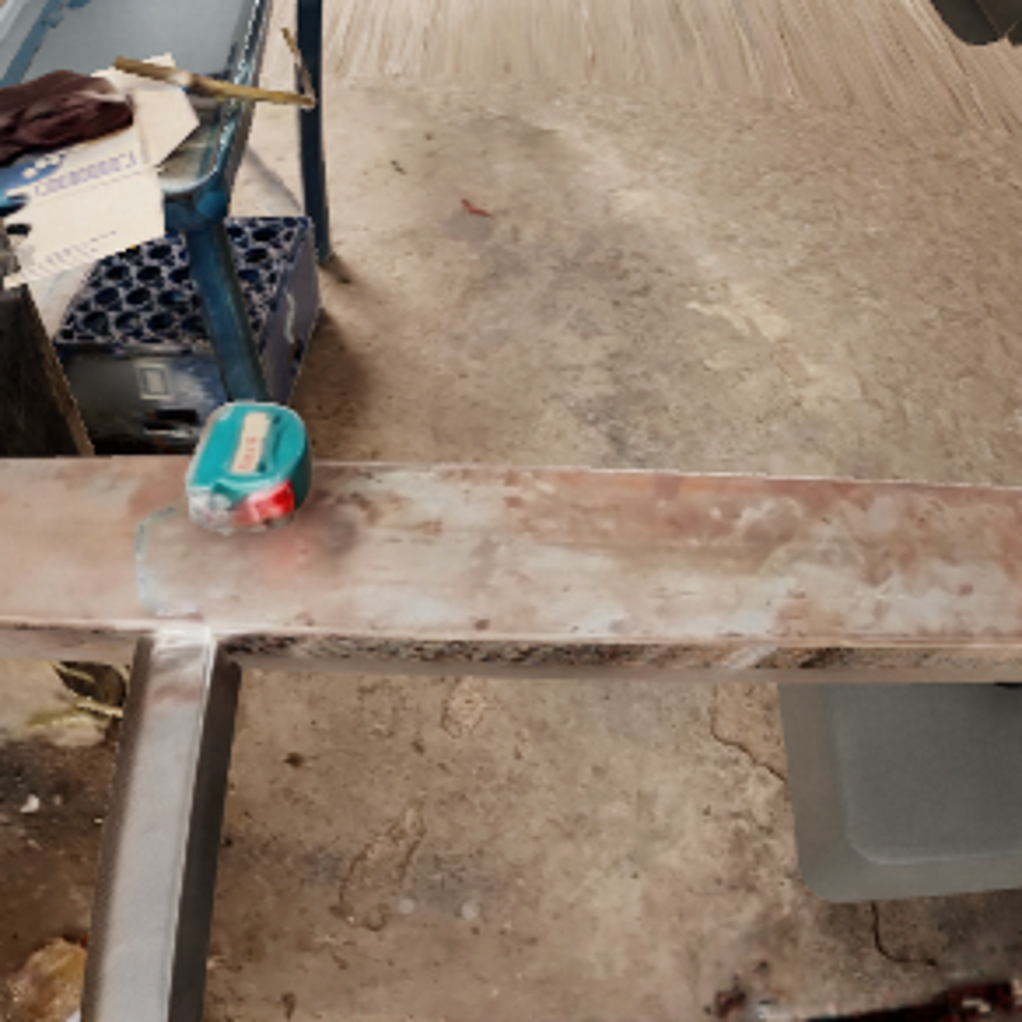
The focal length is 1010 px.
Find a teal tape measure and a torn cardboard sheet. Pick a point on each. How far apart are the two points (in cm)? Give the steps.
Teal tape measure: pixel (239, 463), depth ≈ 46.1 cm
Torn cardboard sheet: pixel (96, 190), depth ≈ 101.2 cm
Gap across the image ≈ 51.6 cm
Depth gap = 101.2 - 46.1 = 55.1 cm
Straight-line distance = √(gap across the image² + depth gap²) = √(51.6² + 55.1²) = 75.5 cm
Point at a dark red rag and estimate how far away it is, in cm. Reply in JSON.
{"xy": [78, 106], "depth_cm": 103.7}
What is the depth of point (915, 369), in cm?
196.0
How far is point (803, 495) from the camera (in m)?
0.52
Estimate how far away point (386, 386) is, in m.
1.83
